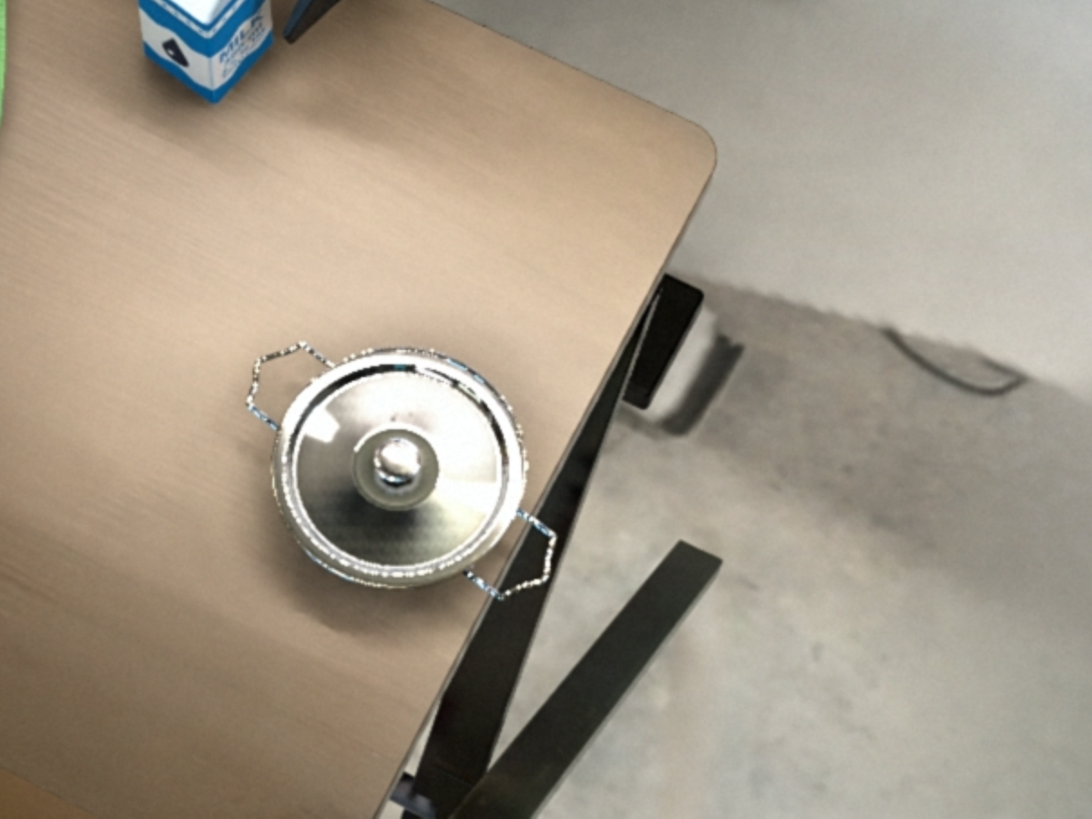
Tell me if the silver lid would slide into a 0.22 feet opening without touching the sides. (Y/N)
N
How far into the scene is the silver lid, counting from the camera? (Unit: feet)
4.6 feet
